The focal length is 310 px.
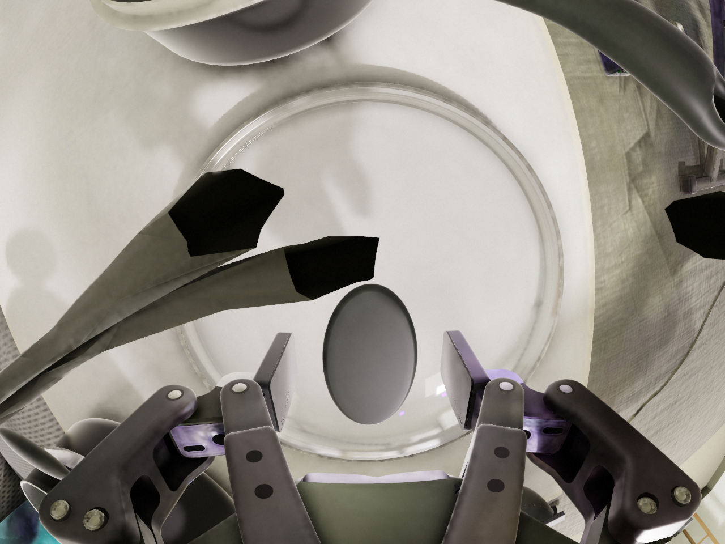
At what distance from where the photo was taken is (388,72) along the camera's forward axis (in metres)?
0.141

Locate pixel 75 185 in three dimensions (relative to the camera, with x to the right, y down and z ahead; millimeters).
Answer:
(-206, -62, 151)

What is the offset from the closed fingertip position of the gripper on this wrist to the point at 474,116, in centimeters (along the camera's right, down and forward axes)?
(5.2, -10.9, 0.4)

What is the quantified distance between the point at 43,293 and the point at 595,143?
0.965 metres

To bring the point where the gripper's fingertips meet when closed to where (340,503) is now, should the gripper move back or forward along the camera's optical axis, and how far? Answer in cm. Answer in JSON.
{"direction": "back", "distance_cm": 8.2}

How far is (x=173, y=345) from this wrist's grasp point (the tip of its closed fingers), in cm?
14.3

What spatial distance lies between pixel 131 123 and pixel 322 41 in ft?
0.417

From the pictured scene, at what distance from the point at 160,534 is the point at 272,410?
0.053 metres

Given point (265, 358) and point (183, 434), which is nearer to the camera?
point (183, 434)

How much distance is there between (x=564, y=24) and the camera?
66mm

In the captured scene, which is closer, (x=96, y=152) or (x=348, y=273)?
(x=348, y=273)

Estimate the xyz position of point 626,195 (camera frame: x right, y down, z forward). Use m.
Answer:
(0.674, -0.194, 0.581)

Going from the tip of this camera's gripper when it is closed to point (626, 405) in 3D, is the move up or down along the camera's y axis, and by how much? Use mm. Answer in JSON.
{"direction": "down", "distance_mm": 447}

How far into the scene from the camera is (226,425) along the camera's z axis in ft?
0.210

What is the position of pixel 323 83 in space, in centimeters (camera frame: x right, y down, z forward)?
(-2.0, -9.9, 14.3)

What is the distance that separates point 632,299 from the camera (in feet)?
2.156

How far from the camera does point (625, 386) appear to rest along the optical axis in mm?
742

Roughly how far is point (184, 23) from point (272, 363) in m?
0.123

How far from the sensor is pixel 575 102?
1.727 feet

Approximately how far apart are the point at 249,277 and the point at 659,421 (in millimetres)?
1685

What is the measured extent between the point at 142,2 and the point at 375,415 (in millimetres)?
183

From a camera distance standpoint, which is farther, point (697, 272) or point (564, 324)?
point (697, 272)

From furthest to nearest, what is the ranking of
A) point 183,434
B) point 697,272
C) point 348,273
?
1. point 697,272
2. point 183,434
3. point 348,273

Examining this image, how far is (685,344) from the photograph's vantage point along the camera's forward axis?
716 mm

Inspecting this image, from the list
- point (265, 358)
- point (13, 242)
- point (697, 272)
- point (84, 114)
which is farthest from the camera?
point (697, 272)

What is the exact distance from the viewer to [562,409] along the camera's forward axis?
0.220ft

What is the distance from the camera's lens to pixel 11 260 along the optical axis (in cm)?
16.4
